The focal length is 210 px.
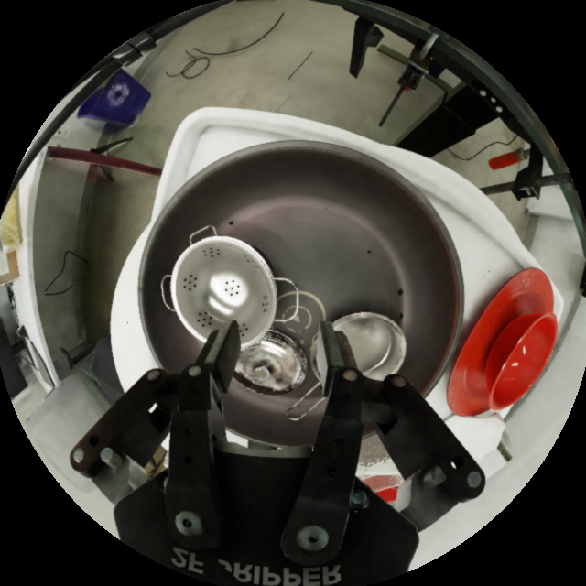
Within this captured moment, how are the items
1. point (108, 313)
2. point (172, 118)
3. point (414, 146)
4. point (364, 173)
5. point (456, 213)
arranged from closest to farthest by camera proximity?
point (364, 173) → point (456, 213) → point (414, 146) → point (172, 118) → point (108, 313)

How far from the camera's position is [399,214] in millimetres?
151

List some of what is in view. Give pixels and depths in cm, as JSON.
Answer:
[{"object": "colander", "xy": [223, 285], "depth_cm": 19.7}, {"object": "empty red bowl", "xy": [522, 346], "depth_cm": 18.2}]

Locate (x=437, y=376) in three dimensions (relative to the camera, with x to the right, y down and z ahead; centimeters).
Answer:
(14.1, 8.2, 15.8)

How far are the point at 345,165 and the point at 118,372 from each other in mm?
504

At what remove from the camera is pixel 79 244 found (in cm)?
97.5

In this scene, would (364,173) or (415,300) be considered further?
(415,300)

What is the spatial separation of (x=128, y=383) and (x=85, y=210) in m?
1.58

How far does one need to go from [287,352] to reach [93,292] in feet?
6.08

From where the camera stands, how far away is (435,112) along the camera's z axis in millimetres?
202

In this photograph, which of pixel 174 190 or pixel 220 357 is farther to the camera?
pixel 174 190

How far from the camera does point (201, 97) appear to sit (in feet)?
2.27

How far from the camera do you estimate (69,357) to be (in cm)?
44.4

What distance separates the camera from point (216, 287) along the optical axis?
0.20m

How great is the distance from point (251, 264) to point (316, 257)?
0.198 ft

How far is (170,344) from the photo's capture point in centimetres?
20.6

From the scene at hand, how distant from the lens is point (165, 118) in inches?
28.91

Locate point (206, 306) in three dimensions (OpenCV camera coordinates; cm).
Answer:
(-8.7, 1.3, 19.8)
